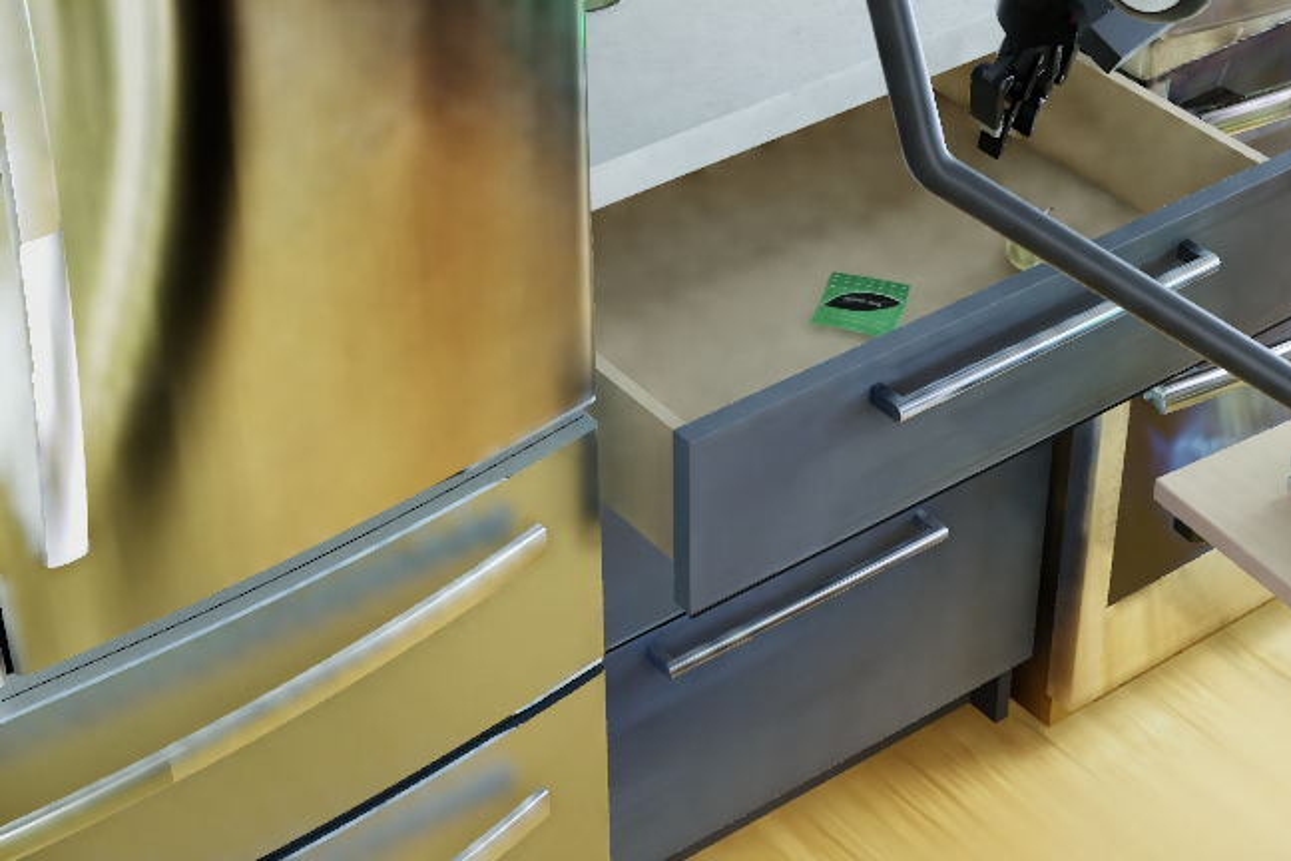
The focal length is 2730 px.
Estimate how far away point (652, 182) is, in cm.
213.2
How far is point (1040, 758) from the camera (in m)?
2.881
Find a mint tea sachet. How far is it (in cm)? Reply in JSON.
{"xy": [857, 299], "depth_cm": 227.2}
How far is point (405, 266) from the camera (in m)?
1.703
